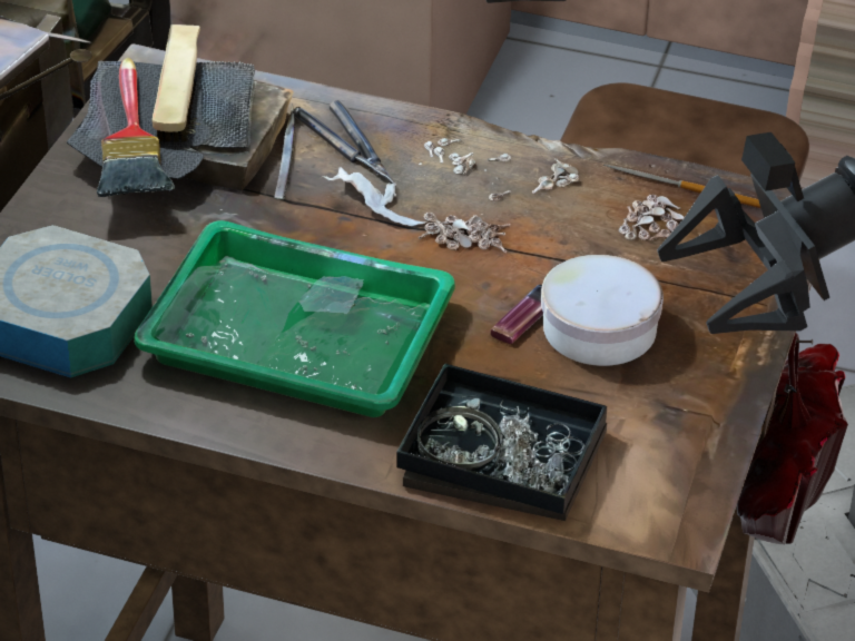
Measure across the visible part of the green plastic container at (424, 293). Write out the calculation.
True size ≈ 23.8 cm
Opposite edges: (168, 284), (426, 348)
Size in the image = √((426 − 168)² + (348 − 284)²) = 266 px
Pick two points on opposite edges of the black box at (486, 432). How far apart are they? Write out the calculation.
True size ≈ 14.9 cm
Opposite edges: (417, 413), (587, 460)
Size in the image = √((587 − 417)² + (460 − 413)²) = 176 px
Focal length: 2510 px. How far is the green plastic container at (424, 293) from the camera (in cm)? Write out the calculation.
Depth = focal length × true size / size in the image = 2510 × 23.8 / 266 = 224.6 cm
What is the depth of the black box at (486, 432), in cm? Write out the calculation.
Depth = focal length × true size / size in the image = 2510 × 14.9 / 176 = 212.5 cm
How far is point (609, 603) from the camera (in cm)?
208.7
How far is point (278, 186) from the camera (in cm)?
234.7
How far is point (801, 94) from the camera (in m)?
3.50
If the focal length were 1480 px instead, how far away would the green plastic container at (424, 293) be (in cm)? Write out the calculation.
Depth = focal length × true size / size in the image = 1480 × 23.8 / 266 = 132.4 cm
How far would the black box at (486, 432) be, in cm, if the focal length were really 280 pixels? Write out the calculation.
Depth = focal length × true size / size in the image = 280 × 14.9 / 176 = 23.7 cm
